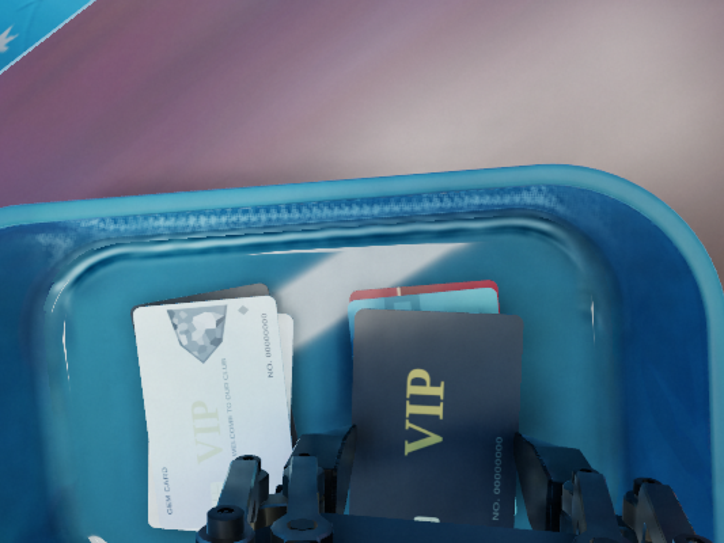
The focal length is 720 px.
What's the z-distance of the white card at (285,337) from the camera? -> Maybe 0.266 m.
I need to know: is the surface at (79,231) over 0.4 m from the camera? -> No
What is the true 3D distance from the surface at (629,426) to the surface at (79,231)? -> I get 0.199 m.
What distance is the surface at (304,41) from the camera at? -> Looks like 0.268 m.
is the surface at (629,426) closer than 0.4 m to the camera -> Yes
distance camera the surface at (636,37) -> 0.258 m from the camera.
